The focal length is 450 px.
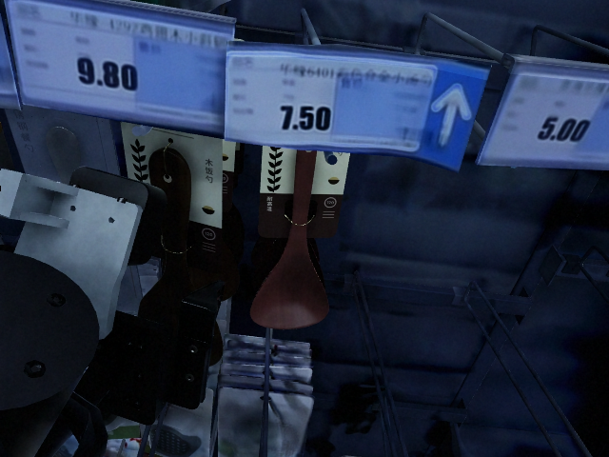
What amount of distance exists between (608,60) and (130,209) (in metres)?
0.55

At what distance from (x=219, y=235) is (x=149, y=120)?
146 millimetres

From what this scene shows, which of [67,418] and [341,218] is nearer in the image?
[67,418]

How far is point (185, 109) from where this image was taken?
185mm

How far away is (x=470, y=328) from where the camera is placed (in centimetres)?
77.7

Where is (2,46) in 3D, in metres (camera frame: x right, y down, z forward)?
(-0.113, -0.068, 0.170)

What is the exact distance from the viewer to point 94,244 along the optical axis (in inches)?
8.24

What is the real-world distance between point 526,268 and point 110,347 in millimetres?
631

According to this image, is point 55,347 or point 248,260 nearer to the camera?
point 55,347

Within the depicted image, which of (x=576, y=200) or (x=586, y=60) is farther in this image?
(x=576, y=200)

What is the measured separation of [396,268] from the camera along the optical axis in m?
0.70

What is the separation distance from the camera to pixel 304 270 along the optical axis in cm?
43.9

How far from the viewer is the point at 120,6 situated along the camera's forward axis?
163mm

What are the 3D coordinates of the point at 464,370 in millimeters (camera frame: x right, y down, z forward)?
(299, 265, 843)

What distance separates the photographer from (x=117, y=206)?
20.9 centimetres

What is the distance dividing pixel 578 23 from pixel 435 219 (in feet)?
0.93

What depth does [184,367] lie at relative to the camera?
256mm
